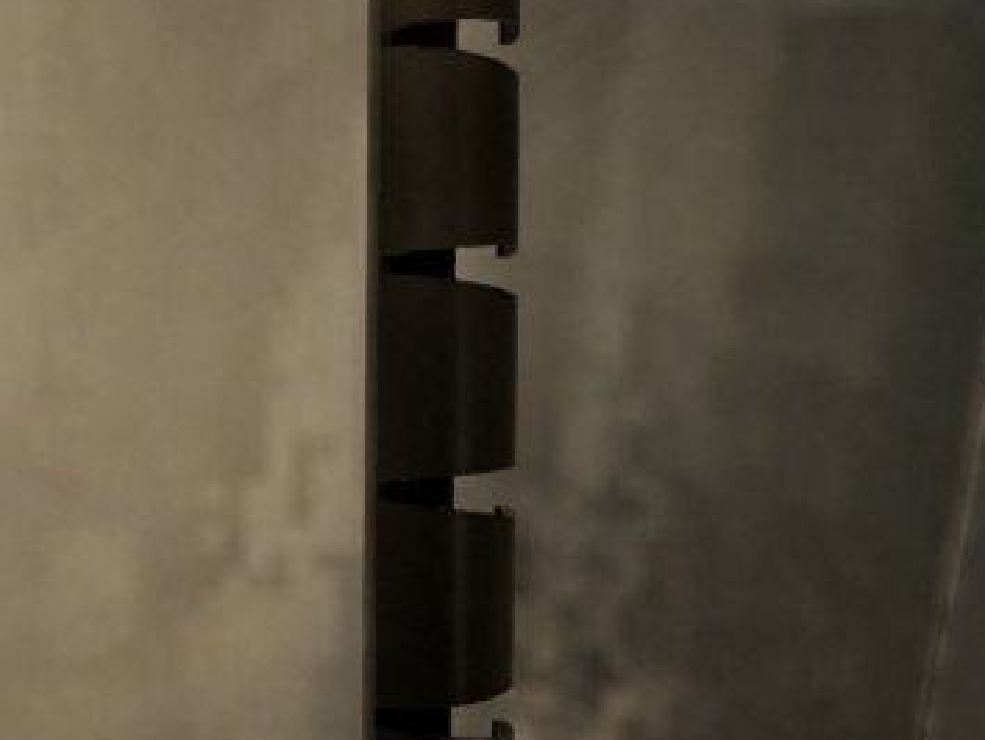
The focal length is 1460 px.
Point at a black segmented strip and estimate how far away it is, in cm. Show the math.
Position in the image: (449, 338)
Edge pixels: (362, 543), (514, 544)
Span in the image = √((514 − 362)² + (544 − 543)²) = 152 px
Physical span ≈ 1.0 cm
Distance from the camera = focal length × physical span / span in the image = 1460 × 1.0 / 152 = 9.6 cm
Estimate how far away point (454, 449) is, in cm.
9.7
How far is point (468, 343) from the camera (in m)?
0.098
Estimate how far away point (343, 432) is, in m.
0.252
